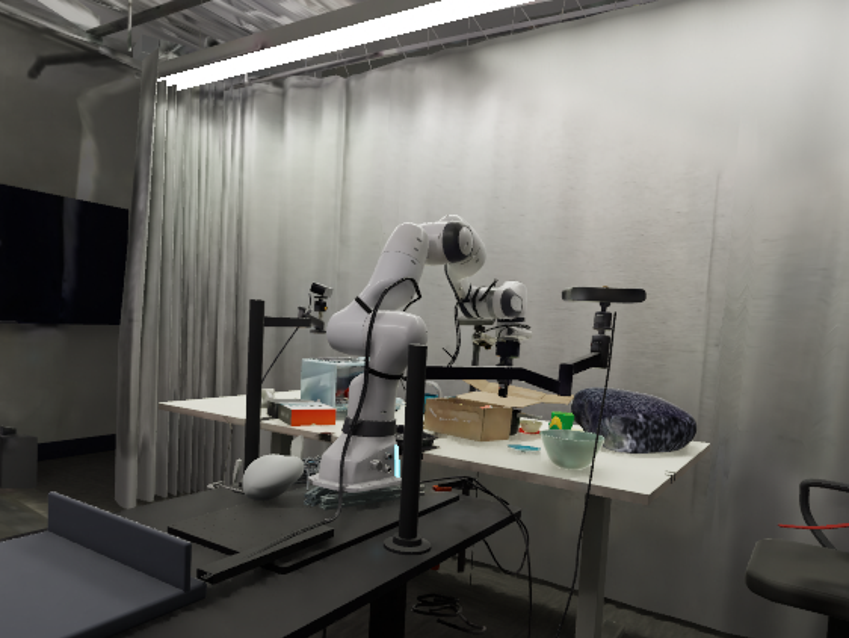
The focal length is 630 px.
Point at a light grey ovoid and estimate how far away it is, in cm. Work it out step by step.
Position in the image: (275, 475)
Opposite edges: (243, 490), (303, 458)
Apparent size = sqrt((303 - 243)^2 + (490 - 458)^2) = 68 px
True size: about 14.3 cm
Distance = focal length * true size / apparent size = 630 * 14.3 / 68 = 132.5 cm
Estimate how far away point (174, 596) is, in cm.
87.2
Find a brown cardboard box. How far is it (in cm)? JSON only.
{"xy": [520, 396], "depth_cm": 223.2}
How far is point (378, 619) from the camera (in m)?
1.563
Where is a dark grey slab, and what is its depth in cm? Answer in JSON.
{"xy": [21, 591], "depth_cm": 85.7}
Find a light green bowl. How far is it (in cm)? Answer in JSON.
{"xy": [556, 442], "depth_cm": 163.9}
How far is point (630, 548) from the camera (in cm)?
260.3
